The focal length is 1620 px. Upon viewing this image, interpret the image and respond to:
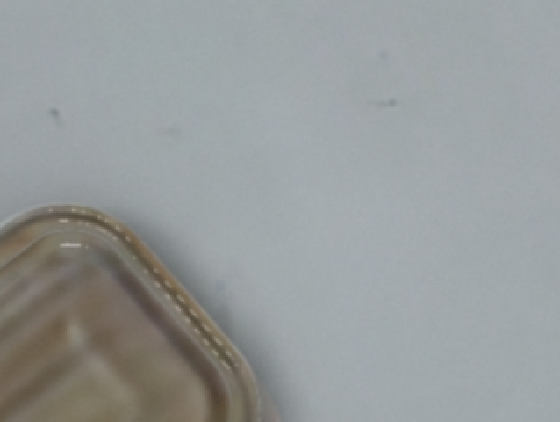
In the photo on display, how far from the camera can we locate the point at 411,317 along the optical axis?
24.43 inches

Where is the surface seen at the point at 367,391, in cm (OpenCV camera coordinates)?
(3.3, 6.7, 61.0)

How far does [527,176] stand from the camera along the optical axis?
64.4 cm

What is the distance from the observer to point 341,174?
0.632m

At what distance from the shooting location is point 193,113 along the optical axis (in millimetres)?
631

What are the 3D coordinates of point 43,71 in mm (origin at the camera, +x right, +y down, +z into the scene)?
(-92, -54, 626)

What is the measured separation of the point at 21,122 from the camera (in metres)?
0.619

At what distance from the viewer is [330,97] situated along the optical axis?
64.1 centimetres

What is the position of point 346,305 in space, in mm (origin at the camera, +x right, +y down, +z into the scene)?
(25, 36, 618)

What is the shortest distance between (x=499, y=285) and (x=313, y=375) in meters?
0.082

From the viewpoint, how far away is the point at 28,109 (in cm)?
62.1

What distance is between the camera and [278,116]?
2.084ft

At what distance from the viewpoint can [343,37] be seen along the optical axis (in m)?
0.649
